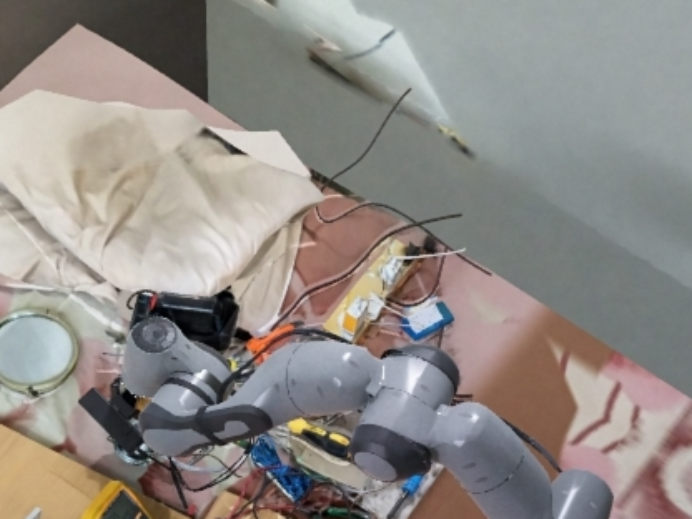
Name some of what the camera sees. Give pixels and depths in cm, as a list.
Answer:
- beige pillow [212, 207]: 312.9 cm
- round mirror [37, 370]: 305.5 cm

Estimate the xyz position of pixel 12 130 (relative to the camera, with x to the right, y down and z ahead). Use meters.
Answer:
(-0.616, -0.237, 3.213)

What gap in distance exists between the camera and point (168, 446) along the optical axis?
261.8 cm

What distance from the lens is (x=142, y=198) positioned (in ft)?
10.316

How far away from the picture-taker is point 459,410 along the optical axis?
2417mm

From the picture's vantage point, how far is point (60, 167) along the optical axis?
125.01 inches

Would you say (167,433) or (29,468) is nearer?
(167,433)

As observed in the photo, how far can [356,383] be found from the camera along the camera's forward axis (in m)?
2.427

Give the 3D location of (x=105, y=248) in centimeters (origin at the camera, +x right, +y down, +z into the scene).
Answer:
(-43.4, -1.8, 311.7)

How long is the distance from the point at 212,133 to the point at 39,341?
50.5 centimetres

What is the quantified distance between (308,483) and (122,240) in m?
0.568

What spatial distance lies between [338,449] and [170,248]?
1.571 ft

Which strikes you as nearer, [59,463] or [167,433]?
[167,433]

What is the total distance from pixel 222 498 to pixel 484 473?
677mm

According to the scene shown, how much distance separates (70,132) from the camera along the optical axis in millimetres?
3211

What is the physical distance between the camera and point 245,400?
251.6cm

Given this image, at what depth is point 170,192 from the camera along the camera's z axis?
314.7 cm
